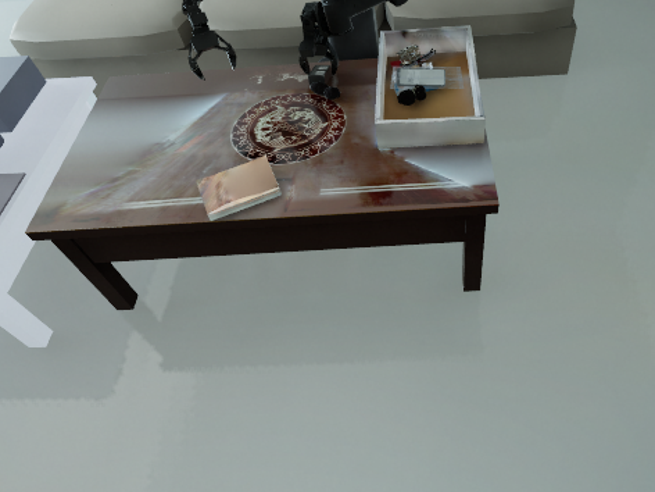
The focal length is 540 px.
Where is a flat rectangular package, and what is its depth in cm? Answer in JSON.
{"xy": [430, 78], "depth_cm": 185.7}
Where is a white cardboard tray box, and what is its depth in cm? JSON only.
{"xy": [462, 120], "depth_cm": 161.8}
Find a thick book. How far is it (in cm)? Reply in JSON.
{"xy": [219, 193], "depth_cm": 157.4}
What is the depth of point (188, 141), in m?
1.794
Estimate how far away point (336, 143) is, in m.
1.738
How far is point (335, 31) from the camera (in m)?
1.777
